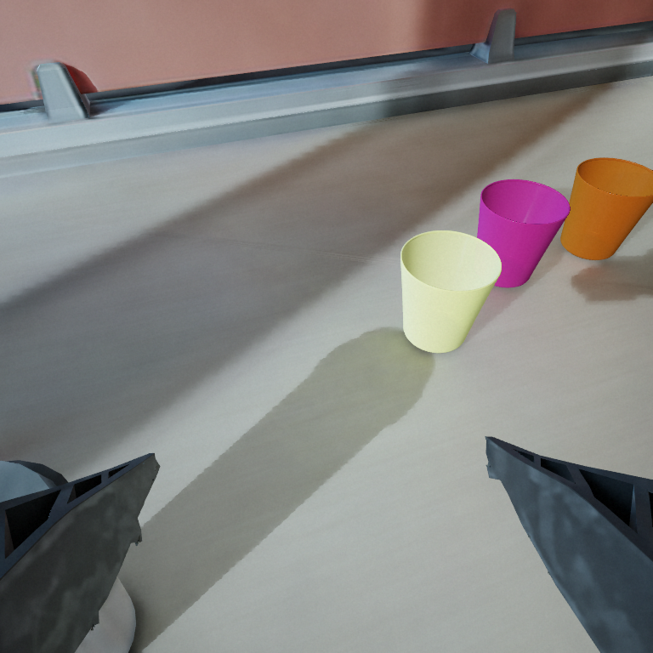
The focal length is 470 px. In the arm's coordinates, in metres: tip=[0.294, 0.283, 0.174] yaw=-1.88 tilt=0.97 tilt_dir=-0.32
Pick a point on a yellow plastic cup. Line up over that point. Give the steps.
Yellow plastic cup: pixel (459, 270)
Spot straight below the gripper: (327, 638)
Offset right in the image ≈ 0.123 m
Offset up in the image ≈ 0.255 m
Image right, in the arm's axes = (cos(yaw), sin(yaw)) = (cos(-1.88), sin(-1.88)) = (-0.304, -0.953)
Image up, in the arm's axes = (-sin(yaw), cos(yaw)) = (0.953, -0.304)
Move = offset right * image right + offset up * image up = 0.123 * (-0.304, -0.953) + 0.255 * (0.953, -0.304) = (0.206, -0.195) m
Target = tip + move = (0.294, 0.283) + (0.206, -0.195) = (0.500, 0.088) m
Length of the move = sqrt(0.206^2 + (-0.195)^2) = 0.284 m
Lined up before moving (within 0.02 m)? 0.284 >= 0.02, so no
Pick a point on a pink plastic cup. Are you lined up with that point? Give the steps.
Pink plastic cup: pixel (525, 221)
Spot straight below the gripper: (327, 638)
Offset right in the image ≈ 0.208 m
Offset up in the image ≈ 0.334 m
Image right, in the arm's axes = (cos(yaw), sin(yaw)) = (cos(-1.88), sin(-1.88)) = (-0.304, -0.953)
Image up, in the arm's axes = (-sin(yaw), cos(yaw)) = (0.953, -0.304)
Move = offset right * image right + offset up * image up = 0.208 * (-0.304, -0.953) + 0.334 * (0.953, -0.304) = (0.255, -0.300) m
Target = tip + move = (0.294, 0.283) + (0.255, -0.300) = (0.549, -0.017) m
Length of the move = sqrt(0.255^2 + (-0.300)^2) = 0.394 m
Lined up (within 0.02 m)? 0.394 >= 0.02, so no
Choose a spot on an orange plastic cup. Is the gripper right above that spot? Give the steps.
Orange plastic cup: pixel (599, 226)
Spot straight below the gripper: (327, 638)
Offset right in the image ≈ 0.275 m
Offset up in the image ≈ 0.320 m
Image right, in the arm's axes = (cos(yaw), sin(yaw)) = (cos(-1.88), sin(-1.88)) = (-0.304, -0.953)
Image up, in the arm's axes = (-sin(yaw), cos(yaw)) = (0.953, -0.304)
Move = offset right * image right + offset up * image up = 0.275 * (-0.304, -0.953) + 0.320 * (0.953, -0.304) = (0.221, -0.359) m
Target = tip + move = (0.294, 0.283) + (0.221, -0.359) = (0.515, -0.076) m
Length of the move = sqrt(0.221^2 + (-0.359)^2) = 0.422 m
Lined up (within 0.02 m)? 0.422 >= 0.02, so no
